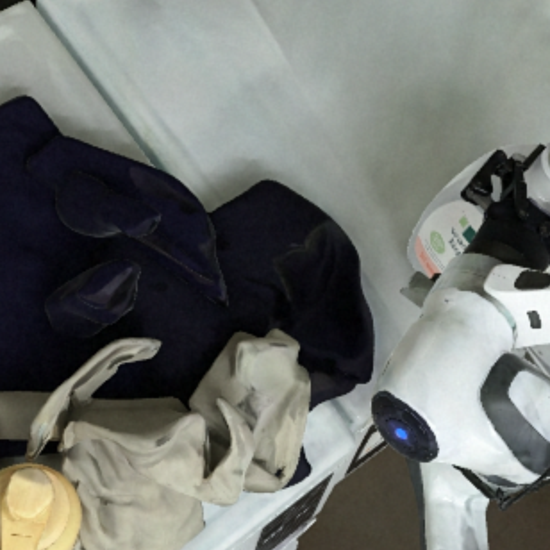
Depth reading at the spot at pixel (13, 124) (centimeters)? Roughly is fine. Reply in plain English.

I'd say 111 cm.

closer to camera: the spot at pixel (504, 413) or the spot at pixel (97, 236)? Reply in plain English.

It looks like the spot at pixel (504, 413) is nearer.

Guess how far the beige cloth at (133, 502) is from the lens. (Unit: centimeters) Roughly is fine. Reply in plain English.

The camera is 98 cm from the beige cloth at (133, 502).

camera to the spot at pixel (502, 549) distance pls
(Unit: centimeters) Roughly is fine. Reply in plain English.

Close to 233 cm.

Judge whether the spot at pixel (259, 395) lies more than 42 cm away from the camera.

yes

